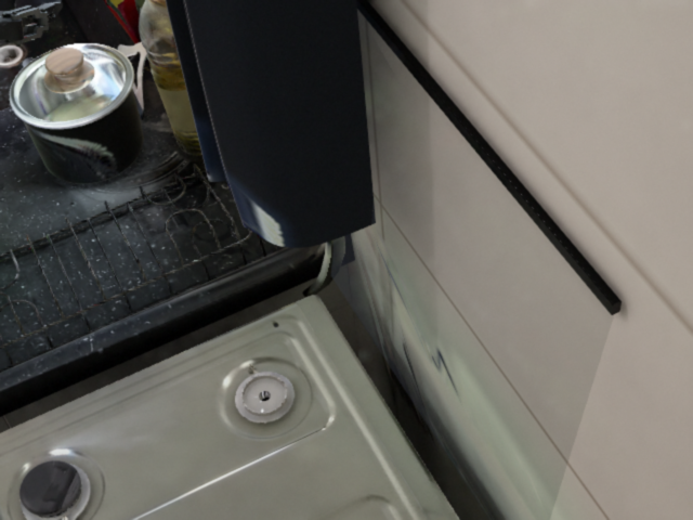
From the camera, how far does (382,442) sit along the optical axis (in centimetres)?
136.6

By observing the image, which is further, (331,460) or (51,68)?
(51,68)

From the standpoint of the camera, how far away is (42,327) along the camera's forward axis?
147.9 cm

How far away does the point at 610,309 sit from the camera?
0.88 metres

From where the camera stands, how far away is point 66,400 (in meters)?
1.54

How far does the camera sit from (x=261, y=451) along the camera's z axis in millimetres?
1376

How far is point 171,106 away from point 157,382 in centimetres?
40.5

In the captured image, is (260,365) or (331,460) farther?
(260,365)

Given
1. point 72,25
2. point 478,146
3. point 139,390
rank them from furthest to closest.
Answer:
point 72,25 → point 139,390 → point 478,146

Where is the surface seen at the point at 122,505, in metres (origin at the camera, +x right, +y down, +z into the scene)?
(-0.256, 0.281, 1.345)

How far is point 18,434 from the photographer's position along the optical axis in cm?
140.7

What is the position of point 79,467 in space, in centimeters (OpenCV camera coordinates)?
(-31.4, 24.4, 138.3)

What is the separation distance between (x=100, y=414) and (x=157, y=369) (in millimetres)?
87

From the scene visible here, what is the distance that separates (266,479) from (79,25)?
3.453 feet

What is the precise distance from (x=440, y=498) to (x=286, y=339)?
0.29 meters

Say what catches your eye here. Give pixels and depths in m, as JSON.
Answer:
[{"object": "glass pot lid", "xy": [64, 86], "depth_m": 1.595}, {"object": "dark wire stove grate", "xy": [22, 329], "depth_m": 1.472}, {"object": "black burner cap", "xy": [47, 481], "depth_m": 1.352}]

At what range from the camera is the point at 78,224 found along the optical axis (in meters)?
1.62

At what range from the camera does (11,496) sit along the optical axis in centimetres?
136.5
